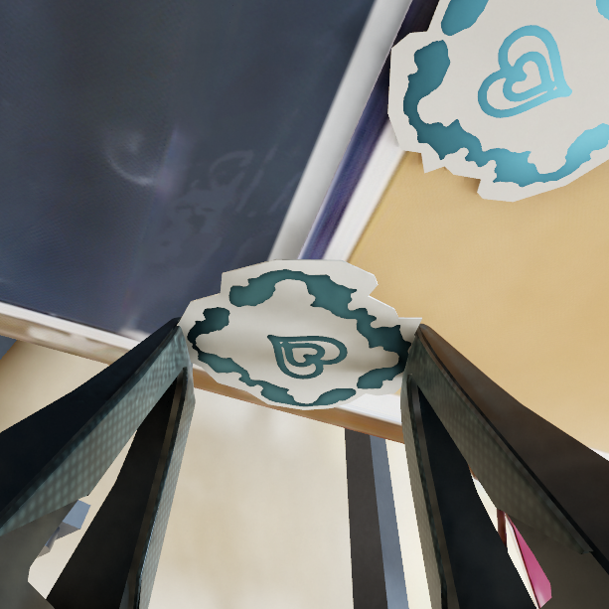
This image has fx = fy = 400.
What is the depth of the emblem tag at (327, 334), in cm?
9.4
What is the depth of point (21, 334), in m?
0.151
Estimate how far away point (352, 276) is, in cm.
8.0
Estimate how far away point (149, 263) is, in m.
0.129
